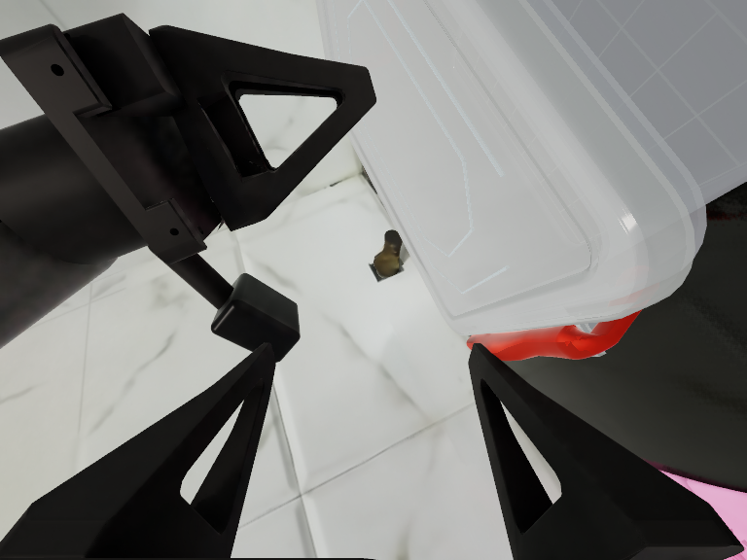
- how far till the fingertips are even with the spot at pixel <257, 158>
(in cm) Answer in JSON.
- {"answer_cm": 3.9}
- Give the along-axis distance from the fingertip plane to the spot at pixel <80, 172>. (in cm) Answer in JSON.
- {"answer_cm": 1.4}
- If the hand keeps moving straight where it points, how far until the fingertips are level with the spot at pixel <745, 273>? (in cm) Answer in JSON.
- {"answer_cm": 0.6}
